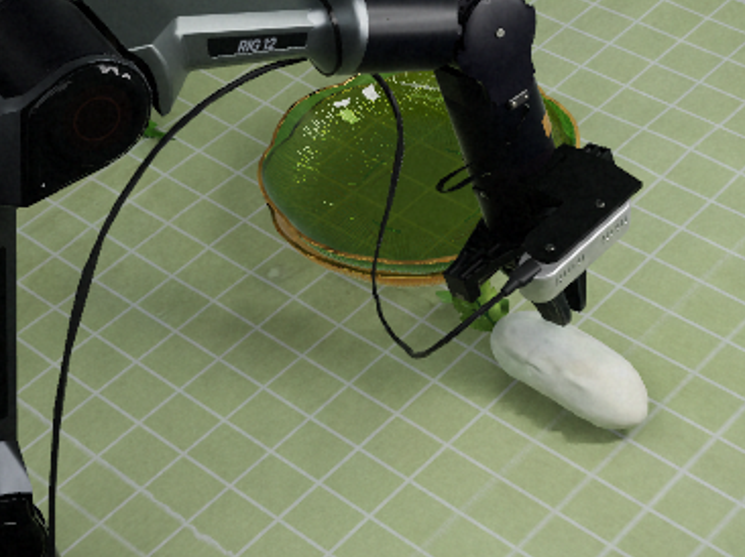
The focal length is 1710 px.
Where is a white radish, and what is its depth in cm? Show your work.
Location: (552, 348)
Edge pixels: (544, 394), (581, 331)
Span in the image = √((581 − 544)² + (394 − 331)²) = 73 px
Real span ≈ 5.0 cm
Distance = focal length × real span / span in the image = 1710 × 5.0 / 73 = 117.1 cm
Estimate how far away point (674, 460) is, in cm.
115.4
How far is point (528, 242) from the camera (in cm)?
100.0
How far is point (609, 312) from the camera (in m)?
1.258
